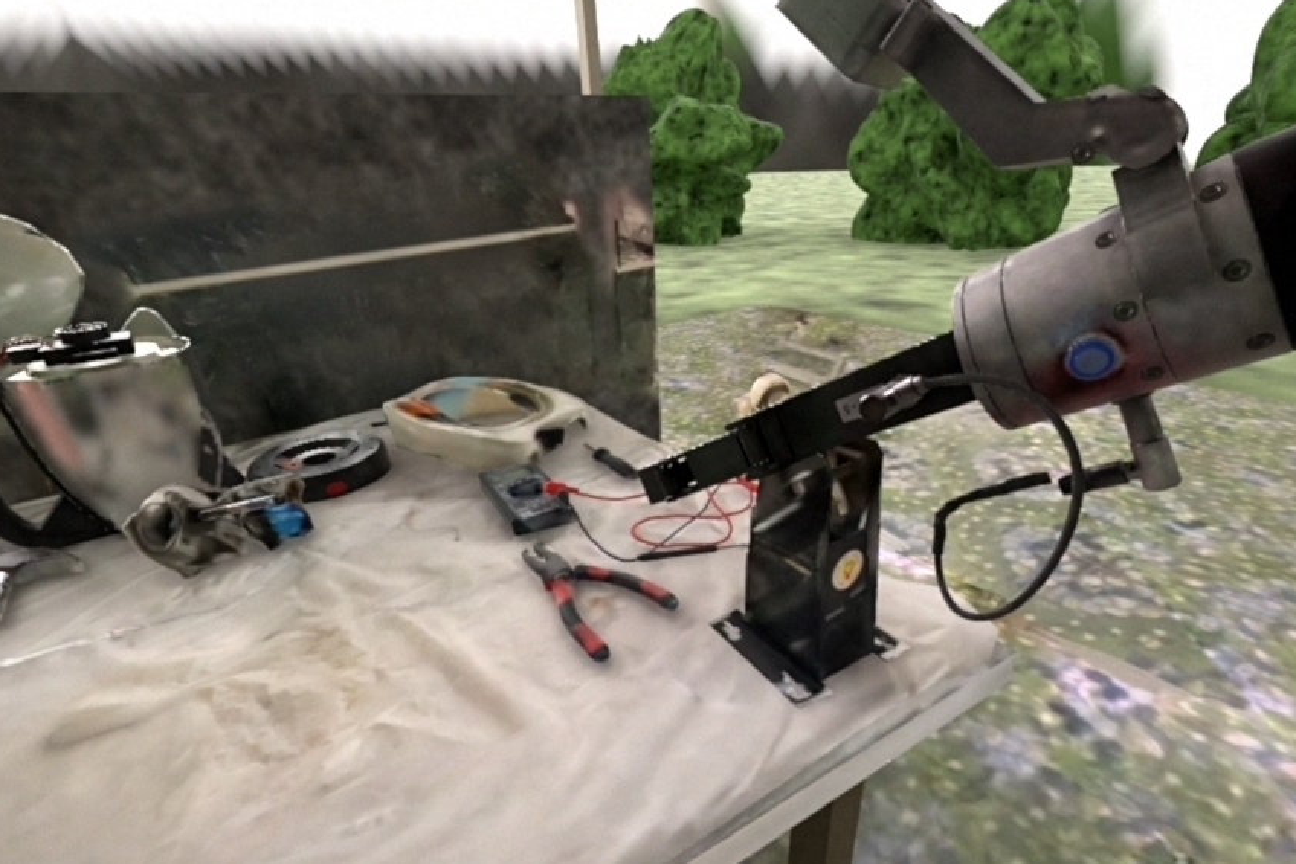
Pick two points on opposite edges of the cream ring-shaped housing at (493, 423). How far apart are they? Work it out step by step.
True size ≈ 26.0 cm
Edges: (387, 423), (588, 423)
Size in the image = 588 − 387 = 201 px
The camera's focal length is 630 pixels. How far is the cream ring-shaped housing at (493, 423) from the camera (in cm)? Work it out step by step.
Distance from the camera = focal length × true size / size in the image = 630 × 26.0 / 201 = 81.5 cm
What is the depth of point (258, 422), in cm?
105.3
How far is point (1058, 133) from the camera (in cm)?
18.0
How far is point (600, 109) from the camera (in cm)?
109.7
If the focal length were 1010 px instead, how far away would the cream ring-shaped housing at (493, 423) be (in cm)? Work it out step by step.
Distance from the camera = focal length × true size / size in the image = 1010 × 26.0 / 201 = 130.6 cm
